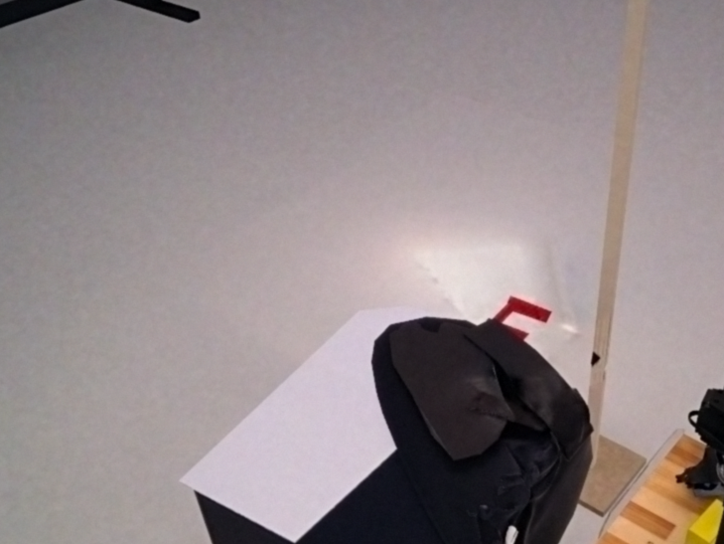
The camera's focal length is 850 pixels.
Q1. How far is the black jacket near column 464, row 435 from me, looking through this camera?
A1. I'd say 1.17m.

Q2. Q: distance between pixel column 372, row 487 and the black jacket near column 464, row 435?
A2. 0.15m

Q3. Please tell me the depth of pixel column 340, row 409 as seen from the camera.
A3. 1.31m or so.

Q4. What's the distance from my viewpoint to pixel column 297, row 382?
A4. Maybe 1.37m.

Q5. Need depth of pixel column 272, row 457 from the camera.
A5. Around 1.25m.

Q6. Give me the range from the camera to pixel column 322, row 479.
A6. Roughly 1.20m from the viewpoint.

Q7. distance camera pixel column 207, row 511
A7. It's 1.23m away.

